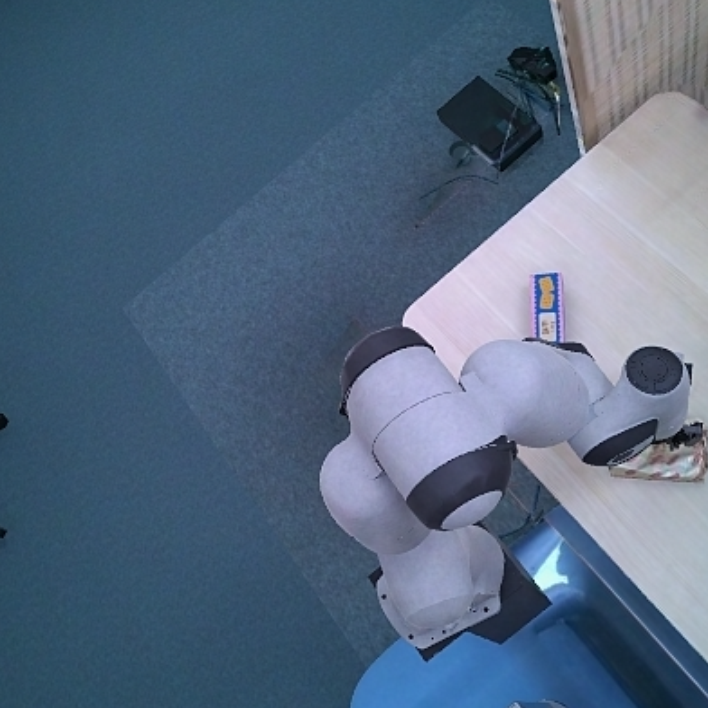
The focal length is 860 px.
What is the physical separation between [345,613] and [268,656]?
240 millimetres

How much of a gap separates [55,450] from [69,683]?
71.2 centimetres

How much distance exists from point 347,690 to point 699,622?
1112 mm

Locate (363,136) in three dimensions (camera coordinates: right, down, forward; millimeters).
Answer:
(32, -709, 2797)

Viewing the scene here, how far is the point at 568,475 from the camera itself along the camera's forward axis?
4.759 ft

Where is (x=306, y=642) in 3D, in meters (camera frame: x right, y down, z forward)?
(-0.126, 0.756, 2.251)

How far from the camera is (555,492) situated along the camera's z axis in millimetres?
1447

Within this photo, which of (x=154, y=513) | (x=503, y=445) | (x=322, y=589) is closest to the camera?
(x=503, y=445)

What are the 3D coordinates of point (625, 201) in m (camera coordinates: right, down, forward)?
(0.506, -0.284, 1.600)

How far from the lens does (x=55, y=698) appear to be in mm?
2418

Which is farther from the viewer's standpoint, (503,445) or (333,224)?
(333,224)

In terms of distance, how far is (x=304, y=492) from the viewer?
240.7 cm

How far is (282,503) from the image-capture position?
241.6 cm

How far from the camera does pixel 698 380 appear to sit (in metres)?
1.441

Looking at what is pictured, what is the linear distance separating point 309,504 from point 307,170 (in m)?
1.109

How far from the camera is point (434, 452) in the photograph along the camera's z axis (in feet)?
2.627

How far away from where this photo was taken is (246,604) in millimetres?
2341

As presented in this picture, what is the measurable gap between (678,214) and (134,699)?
1.860m

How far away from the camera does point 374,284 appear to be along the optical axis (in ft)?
8.468

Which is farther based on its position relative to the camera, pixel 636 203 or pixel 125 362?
pixel 125 362

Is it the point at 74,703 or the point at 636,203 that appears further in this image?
the point at 74,703

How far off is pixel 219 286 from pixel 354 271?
46.0cm

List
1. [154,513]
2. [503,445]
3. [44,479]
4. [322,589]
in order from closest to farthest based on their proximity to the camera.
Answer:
1. [503,445]
2. [322,589]
3. [154,513]
4. [44,479]
